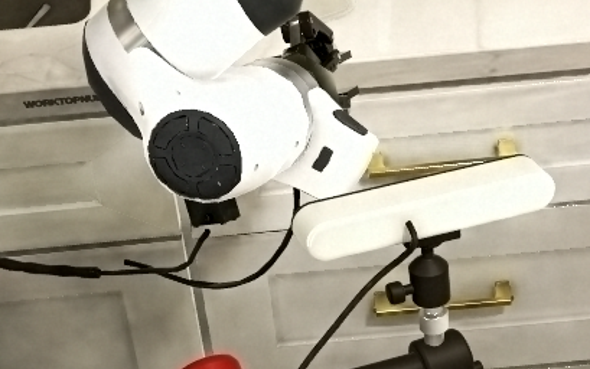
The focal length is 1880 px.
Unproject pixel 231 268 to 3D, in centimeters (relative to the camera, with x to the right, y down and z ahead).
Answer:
(-6.7, 8.9, 199.0)

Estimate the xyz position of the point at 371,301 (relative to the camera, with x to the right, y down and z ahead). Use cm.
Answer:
(8.4, 12.9, 205.4)

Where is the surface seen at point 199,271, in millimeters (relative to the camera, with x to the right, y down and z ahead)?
(-101, 92, 1991)

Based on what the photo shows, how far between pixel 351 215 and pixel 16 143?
2.320ft

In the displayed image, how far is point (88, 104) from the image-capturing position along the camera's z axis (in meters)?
1.779

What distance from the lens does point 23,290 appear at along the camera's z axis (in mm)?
1998

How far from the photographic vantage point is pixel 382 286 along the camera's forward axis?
80.10 inches

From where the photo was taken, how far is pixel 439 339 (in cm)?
127.1

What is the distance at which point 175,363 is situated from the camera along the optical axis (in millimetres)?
2115

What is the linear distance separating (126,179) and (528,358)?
0.549m

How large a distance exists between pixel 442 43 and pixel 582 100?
0.536ft

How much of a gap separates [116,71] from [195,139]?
0.290 feet

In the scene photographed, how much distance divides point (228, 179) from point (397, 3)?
0.516 meters

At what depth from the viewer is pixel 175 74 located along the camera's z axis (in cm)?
136.0

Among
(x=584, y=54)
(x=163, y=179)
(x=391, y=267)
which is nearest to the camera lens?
(x=391, y=267)

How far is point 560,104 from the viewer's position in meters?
1.828

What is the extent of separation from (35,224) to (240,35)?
2.055 ft

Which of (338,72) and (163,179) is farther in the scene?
(338,72)

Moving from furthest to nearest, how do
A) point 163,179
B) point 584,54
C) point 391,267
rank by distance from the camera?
point 584,54
point 163,179
point 391,267

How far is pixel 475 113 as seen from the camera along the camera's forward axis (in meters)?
1.829

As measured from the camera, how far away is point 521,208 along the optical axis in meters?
1.233
